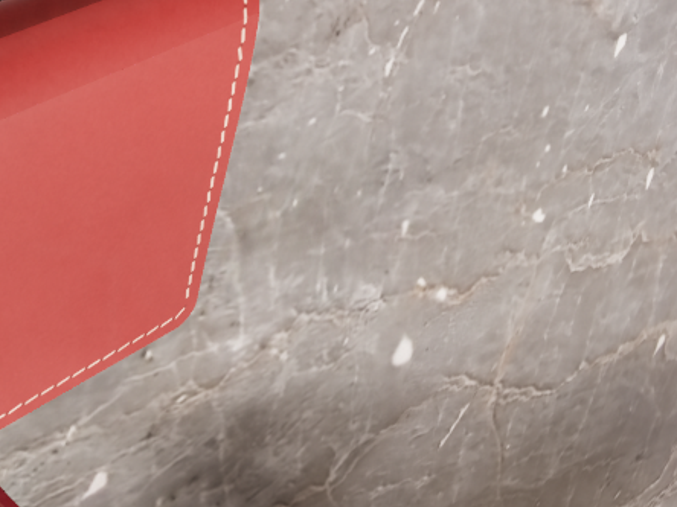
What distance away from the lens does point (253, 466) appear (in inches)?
12.75

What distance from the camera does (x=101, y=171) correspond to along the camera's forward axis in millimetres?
209

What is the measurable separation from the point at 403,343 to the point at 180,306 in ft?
0.364

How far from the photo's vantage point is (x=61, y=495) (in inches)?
10.82

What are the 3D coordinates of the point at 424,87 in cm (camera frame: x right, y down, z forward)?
(1.8, -3.5, 31.7)

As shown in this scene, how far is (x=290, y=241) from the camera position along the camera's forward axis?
0.301 metres

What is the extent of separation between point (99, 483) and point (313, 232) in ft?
0.223

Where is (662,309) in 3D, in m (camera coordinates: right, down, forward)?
(0.103, 0.018, 0.477)

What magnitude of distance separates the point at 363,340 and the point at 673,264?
16.4 cm

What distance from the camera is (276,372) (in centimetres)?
31.6

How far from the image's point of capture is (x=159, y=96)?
0.209m

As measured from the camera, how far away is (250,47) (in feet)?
0.724

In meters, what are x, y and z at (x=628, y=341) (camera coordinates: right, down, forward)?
(0.090, 0.028, 0.466)

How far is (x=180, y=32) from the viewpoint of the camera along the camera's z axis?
0.206 m

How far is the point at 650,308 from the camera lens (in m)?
0.469

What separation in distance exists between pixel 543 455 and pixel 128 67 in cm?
27.9
